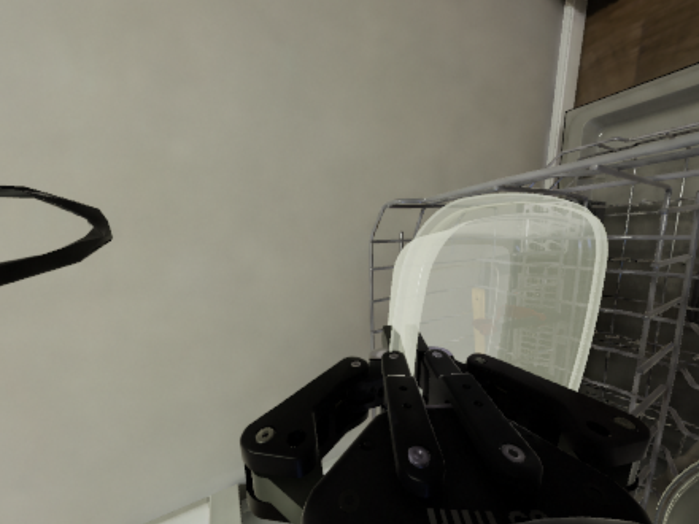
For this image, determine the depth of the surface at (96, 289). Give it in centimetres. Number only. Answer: 30.0
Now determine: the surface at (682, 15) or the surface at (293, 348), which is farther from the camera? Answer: surface at (682, 15)
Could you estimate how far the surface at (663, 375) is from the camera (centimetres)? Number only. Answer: 43.6
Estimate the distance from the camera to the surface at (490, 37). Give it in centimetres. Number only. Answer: 53.7
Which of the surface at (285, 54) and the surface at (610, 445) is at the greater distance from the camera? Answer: surface at (285, 54)
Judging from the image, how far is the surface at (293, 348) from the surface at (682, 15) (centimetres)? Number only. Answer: 102.2
